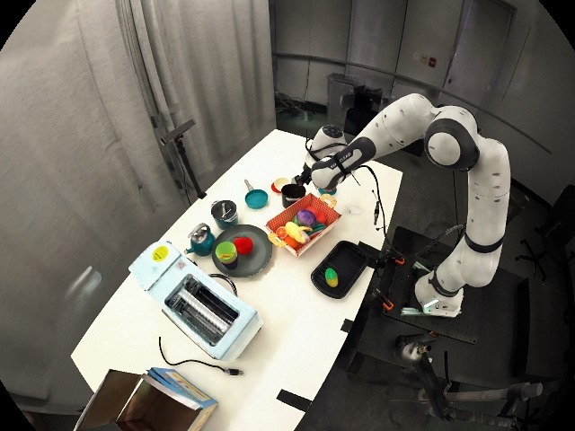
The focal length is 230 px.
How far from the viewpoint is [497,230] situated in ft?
1.212

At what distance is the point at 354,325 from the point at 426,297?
2.970 ft

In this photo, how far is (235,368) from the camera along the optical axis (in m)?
0.643

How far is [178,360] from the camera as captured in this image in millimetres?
642

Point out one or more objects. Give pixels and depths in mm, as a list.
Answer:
- cardboard box (175, 412): 513 mm
- black tray (355, 258): 910 mm
- teal kettle (206, 250): 889 mm
- green cup (227, 246): 842 mm
- light blue toaster (182, 277): 644 mm
- teal frying pan (253, 200): 1108 mm

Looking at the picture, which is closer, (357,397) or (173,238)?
(173,238)

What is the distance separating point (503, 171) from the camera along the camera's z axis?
31.0 cm

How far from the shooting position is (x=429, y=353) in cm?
61.4

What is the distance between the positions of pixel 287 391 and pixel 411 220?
193.5cm

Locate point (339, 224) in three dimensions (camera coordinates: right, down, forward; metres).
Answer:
(0.235, 0.043, 1.019)

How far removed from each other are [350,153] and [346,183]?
647 millimetres

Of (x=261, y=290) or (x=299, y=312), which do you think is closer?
(x=299, y=312)

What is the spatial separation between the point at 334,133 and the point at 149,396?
108.9 centimetres

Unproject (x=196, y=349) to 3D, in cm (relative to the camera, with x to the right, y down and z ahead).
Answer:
(-32.7, 48.2, 67.5)

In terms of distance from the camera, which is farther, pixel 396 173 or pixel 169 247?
pixel 396 173

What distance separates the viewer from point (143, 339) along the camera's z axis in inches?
26.50

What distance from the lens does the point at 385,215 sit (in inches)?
41.34

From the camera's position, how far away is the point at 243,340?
60.3cm
